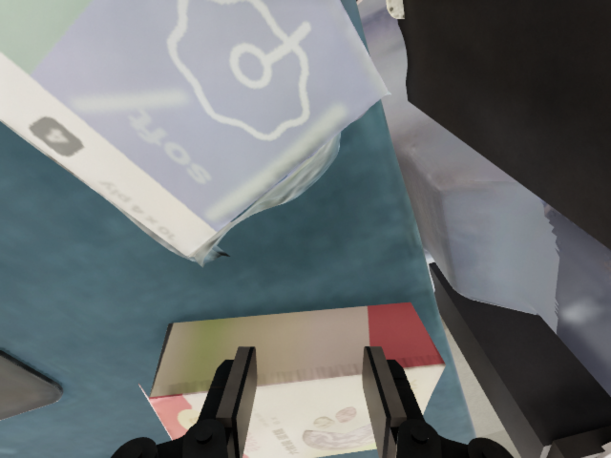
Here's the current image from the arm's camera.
Input: Which is the more faraway one, the surface at (537, 413) or the surface at (488, 311)?
Output: the surface at (488, 311)
Input: How much distance separates the camera from the surface at (311, 399)?
Output: 17.4 cm
Input: In this image, which is closer: the surface at (284, 340) or the surface at (173, 114)?
Output: the surface at (173, 114)
Input: Please give distance of the surface at (173, 114) from the surface at (392, 430).
Output: 11.2 cm
Input: Please report the distance between the lens and the surface at (214, 195).
Output: 9.0 cm
Input: Would you say the surface at (392, 430) lies more than 23 cm from where the camera is? Return a boolean.
Output: false
